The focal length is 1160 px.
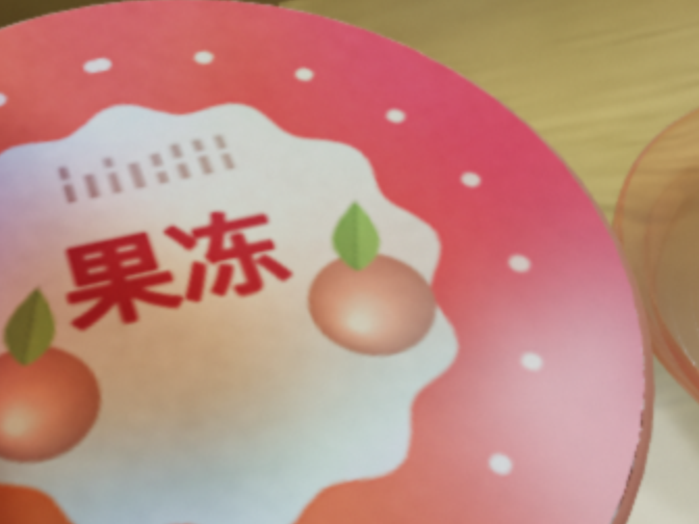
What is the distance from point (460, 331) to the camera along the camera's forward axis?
11.0 cm

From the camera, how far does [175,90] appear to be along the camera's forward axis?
0.412ft

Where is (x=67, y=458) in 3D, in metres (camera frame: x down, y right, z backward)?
(0.017, -0.024, -0.097)

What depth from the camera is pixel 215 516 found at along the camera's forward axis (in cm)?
9.5

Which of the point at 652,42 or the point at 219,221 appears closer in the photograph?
the point at 219,221

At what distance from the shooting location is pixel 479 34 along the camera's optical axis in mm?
267

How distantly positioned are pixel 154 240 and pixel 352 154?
2.3 centimetres

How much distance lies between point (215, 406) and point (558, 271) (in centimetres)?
3.7

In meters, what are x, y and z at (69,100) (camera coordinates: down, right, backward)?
(-0.017, -0.030, -0.123)

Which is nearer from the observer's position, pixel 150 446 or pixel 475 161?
pixel 150 446

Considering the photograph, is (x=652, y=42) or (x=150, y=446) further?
(x=652, y=42)

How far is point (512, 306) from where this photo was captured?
112 mm

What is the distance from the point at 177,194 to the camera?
116 millimetres

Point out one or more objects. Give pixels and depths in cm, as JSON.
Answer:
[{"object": "pink jelly cup", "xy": [404, 414], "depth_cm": 10.3}]

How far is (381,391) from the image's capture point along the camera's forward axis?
0.343 ft

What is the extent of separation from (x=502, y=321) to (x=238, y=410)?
0.027 meters

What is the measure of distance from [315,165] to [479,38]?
0.506ft

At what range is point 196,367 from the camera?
104 millimetres
